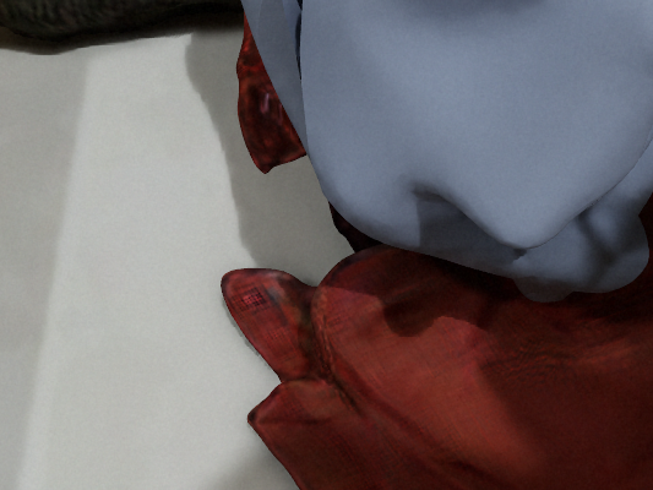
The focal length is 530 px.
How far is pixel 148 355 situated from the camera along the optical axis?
0.27 metres

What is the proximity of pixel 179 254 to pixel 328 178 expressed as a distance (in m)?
0.16

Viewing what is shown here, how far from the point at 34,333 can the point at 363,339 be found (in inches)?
7.15

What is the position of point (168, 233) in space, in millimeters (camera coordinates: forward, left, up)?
(301, 92, 7)

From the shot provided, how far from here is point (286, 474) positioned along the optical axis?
0.24 metres

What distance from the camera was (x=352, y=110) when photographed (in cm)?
14.5

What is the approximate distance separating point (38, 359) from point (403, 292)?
7.66 inches

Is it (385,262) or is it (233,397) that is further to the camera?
(233,397)

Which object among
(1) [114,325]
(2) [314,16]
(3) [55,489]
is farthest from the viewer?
(1) [114,325]

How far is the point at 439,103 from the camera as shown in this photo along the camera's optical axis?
0.444 feet

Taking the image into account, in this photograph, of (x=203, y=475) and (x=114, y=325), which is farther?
(x=114, y=325)

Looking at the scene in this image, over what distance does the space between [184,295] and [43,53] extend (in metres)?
0.22

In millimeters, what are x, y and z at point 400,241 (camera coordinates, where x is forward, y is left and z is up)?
(165, -23, 1)

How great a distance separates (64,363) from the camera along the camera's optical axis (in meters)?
0.27

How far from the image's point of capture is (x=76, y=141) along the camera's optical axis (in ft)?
1.08

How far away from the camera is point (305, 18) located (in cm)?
14.0

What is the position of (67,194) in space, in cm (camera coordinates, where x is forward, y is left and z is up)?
(31.3, 15.7, 3.1)

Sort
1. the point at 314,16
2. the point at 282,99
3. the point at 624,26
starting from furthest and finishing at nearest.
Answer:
the point at 282,99, the point at 314,16, the point at 624,26

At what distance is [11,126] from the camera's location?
33.6 cm

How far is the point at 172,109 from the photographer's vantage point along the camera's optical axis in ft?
1.11

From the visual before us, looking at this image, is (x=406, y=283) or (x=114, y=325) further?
(x=114, y=325)

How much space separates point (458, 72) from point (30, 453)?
25.7cm

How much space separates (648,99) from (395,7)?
0.06 meters
